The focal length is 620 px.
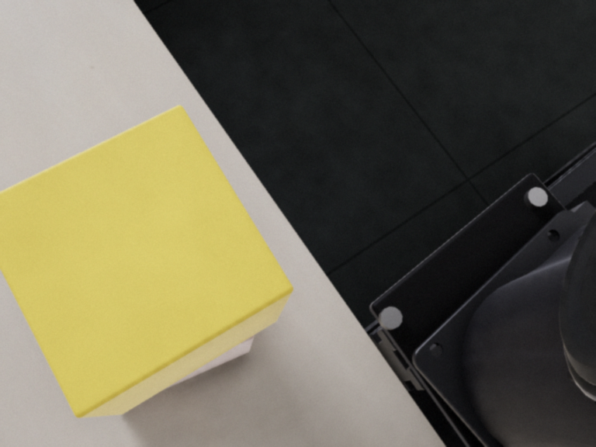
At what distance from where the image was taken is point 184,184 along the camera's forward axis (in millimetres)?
161

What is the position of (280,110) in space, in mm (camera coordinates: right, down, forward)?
(-32, -208, 1132)

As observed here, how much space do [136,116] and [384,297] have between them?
0.146 metres

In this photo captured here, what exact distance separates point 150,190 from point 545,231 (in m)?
0.168

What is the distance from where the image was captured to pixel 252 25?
3.860 feet

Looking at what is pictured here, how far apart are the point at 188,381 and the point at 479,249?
5.36 inches

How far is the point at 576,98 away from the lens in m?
1.205

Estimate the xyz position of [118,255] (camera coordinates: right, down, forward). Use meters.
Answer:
(-0.045, 0.008, 0.154)

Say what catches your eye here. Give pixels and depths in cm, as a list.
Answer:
- yellow cube [109,223]: 15.6 cm

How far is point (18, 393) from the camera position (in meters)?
0.254

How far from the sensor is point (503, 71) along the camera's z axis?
1.206m

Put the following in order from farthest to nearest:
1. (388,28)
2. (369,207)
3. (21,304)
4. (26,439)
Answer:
(388,28) > (369,207) > (26,439) > (21,304)

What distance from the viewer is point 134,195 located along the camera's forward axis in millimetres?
159

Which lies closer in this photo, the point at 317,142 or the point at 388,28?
the point at 317,142

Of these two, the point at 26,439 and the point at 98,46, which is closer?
the point at 26,439

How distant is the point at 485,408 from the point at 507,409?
1.9cm

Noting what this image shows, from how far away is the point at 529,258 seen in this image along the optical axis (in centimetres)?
24.9

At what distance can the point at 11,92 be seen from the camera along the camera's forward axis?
0.291 meters
